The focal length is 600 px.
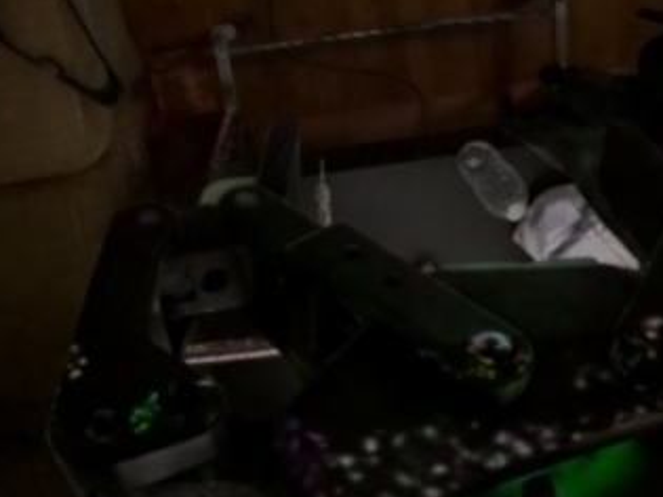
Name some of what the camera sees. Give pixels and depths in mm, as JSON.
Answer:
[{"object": "metal rack", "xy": [219, 161], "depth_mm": 927}, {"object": "dark clothes hanger", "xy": [102, 95], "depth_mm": 818}]

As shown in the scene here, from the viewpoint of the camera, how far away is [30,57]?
75.6cm

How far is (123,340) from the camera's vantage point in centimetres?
8.4

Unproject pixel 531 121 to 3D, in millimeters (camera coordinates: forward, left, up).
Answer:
(832, -292, 181)

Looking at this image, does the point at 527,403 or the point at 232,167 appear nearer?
the point at 527,403

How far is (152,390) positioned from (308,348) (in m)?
0.035

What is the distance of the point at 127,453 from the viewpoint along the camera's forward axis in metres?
0.069

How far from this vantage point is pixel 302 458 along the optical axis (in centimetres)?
7.2

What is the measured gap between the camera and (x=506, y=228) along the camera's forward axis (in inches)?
38.26

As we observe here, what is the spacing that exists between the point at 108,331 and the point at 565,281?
0.073 meters

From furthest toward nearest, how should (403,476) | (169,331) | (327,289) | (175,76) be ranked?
(175,76) → (169,331) → (327,289) → (403,476)

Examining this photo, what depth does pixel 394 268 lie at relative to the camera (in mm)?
91

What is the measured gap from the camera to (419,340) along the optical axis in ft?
0.261

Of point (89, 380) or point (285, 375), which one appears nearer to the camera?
point (89, 380)

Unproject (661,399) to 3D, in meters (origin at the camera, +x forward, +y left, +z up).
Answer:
(0.074, -0.046, -0.023)

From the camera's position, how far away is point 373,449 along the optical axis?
2.85 inches

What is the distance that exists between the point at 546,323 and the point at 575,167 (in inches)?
26.70

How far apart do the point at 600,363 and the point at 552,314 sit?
0.040 ft
